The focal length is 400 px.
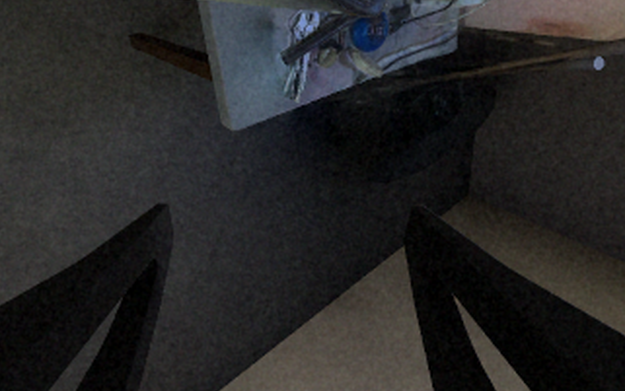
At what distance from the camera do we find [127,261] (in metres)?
0.08

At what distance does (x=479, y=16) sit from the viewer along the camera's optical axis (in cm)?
113.7

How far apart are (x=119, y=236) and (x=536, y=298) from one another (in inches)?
3.19

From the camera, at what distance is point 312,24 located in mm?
772

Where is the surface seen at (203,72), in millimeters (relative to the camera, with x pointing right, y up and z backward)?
(-277, 312, -907)

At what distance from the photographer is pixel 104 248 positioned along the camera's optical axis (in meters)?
0.08

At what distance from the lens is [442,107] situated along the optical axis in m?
1.92

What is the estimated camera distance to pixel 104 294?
75 millimetres

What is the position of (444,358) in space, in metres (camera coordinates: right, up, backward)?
(0.027, -0.033, -0.098)

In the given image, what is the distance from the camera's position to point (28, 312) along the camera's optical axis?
0.06m

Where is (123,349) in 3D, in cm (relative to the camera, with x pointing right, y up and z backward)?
(-4.4, -3.3, -9.5)

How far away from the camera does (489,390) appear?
97 mm

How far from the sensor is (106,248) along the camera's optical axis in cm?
8.2
